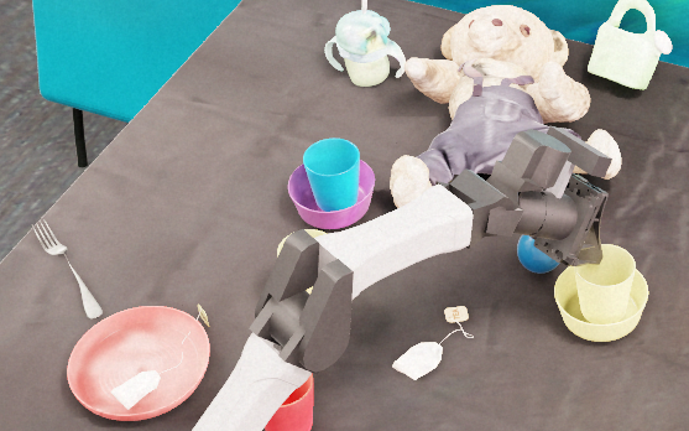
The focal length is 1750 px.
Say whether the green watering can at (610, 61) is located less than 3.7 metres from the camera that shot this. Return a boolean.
true
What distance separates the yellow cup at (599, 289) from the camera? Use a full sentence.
The range from the camera to the yellow cup at (599, 289) is 2.13 metres.
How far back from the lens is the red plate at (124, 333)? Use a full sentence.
In this image, the depth of the red plate at (124, 333) is roughly 2.29 metres.
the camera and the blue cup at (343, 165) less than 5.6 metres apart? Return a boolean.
true
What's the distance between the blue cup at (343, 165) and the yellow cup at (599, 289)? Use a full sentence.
The distance separating the blue cup at (343, 165) and the yellow cup at (599, 289) is roughly 0.46 metres.
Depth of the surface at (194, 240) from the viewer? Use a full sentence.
Along the camera's viewing axis, the surface at (194, 240) is 2.41 metres out.
